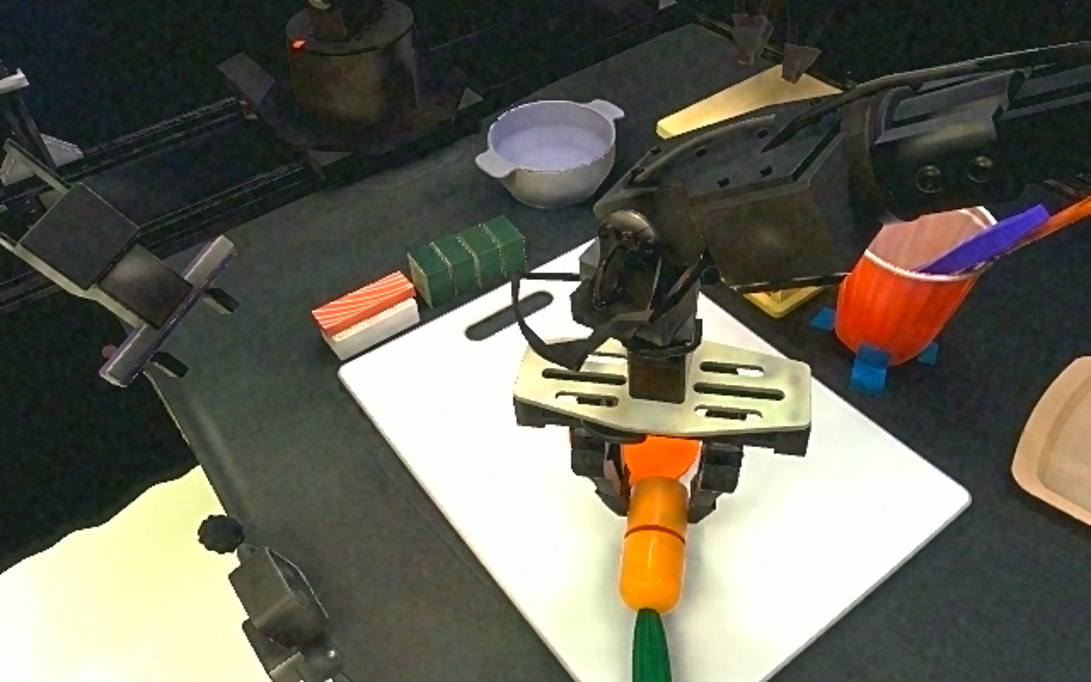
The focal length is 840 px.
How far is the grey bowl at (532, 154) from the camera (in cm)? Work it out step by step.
Physical span ≈ 12.1 cm
Edge pixels: (487, 136), (613, 163)
Apparent span = sqrt((613 - 487)^2 + (163 - 136)^2) = 129 px
Distance = focal length * physical span / apparent span = 840 * 12.1 / 129 = 78.8 cm
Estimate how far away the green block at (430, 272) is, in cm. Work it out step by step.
Physical span ≈ 4.9 cm
Edge pixels: (419, 247), (443, 303)
Apparent span = sqrt((443 - 419)^2 + (303 - 247)^2) = 61 px
Distance = focal length * physical span / apparent span = 840 * 4.9 / 61 = 67.5 cm
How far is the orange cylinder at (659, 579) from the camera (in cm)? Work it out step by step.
Physical span ≈ 3.6 cm
Edge pixels: (619, 575), (683, 582)
Apparent span = sqrt((683 - 619)^2 + (582 - 575)^2) = 64 px
Distance = focal length * physical span / apparent span = 840 * 3.6 / 64 = 47.2 cm
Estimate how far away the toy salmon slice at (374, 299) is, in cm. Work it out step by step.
Physical span ≈ 7.9 cm
Edge pixels: (318, 325), (410, 283)
Apparent span = sqrt((410 - 318)^2 + (325 - 283)^2) = 101 px
Distance = focal length * physical span / apparent span = 840 * 7.9 / 101 = 65.7 cm
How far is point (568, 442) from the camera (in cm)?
57.8
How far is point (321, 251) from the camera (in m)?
0.745
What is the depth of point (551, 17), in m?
1.055
